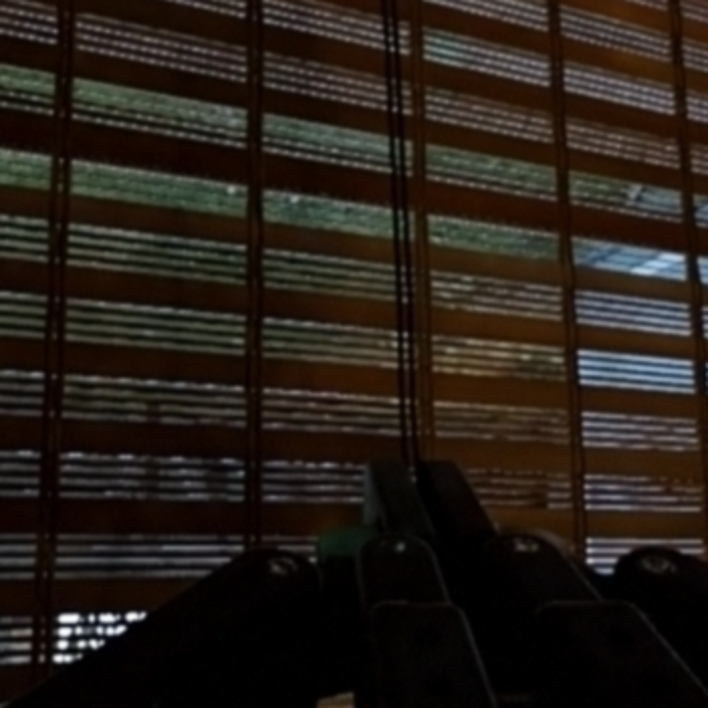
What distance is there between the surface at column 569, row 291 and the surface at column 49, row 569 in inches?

Approx. 6.8 inches

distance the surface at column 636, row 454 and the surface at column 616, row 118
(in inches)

Approx. 4.3 inches

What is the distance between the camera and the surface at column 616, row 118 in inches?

Approx. 11.2 inches

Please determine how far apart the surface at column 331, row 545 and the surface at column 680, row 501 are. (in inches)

Approx. 6.5 inches

